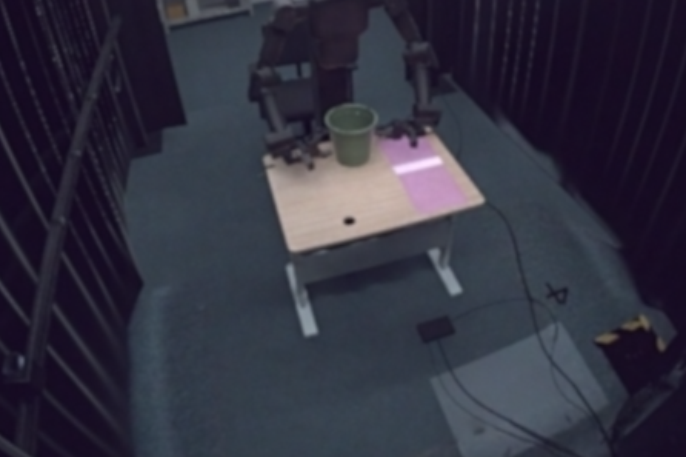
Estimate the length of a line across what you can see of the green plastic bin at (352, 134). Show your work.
Physical span ≈ 27.8 cm
Opposite edges: (352, 104), (352, 167)
Span in the image = 167 - 104 = 63 px
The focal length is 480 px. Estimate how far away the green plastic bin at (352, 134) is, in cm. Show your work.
Depth = focal length × physical span / span in the image = 480 × 27.8 / 63 = 211.8 cm
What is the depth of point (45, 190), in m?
1.568
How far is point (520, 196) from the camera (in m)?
2.643
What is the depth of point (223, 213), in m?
2.837
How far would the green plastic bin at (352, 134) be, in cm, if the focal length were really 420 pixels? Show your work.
Depth = focal length × physical span / span in the image = 420 × 27.8 / 63 = 185.3 cm
